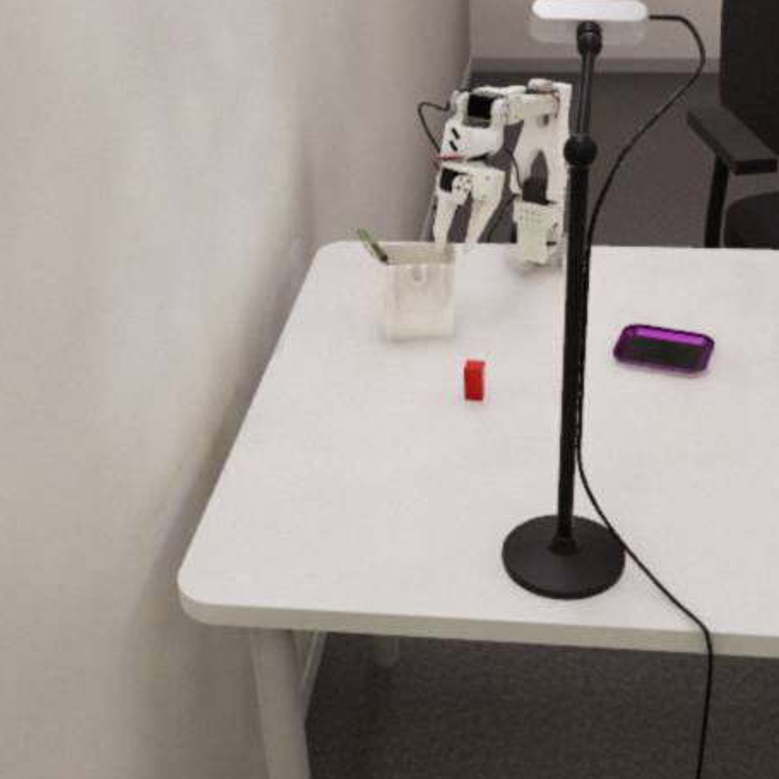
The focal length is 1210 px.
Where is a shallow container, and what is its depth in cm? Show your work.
Pixel: (695, 351)
Edge pixels: (616, 341), (710, 356)
Span in the image = sqrt((710 - 616)^2 + (356 - 341)^2) = 95 px
Real span: about 10.8 cm
Depth = focal length * real span / span in the image = 1210 * 10.8 / 95 = 137.6 cm
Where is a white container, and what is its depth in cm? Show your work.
Pixel: (418, 315)
Edge pixels: (416, 243), (416, 338)
Span in the image = 338 - 243 = 95 px
Real span: about 11.3 cm
Depth = focal length * real span / span in the image = 1210 * 11.3 / 95 = 143.9 cm
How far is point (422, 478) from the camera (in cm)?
119.7
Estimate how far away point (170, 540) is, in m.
1.20
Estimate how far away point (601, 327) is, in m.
1.45
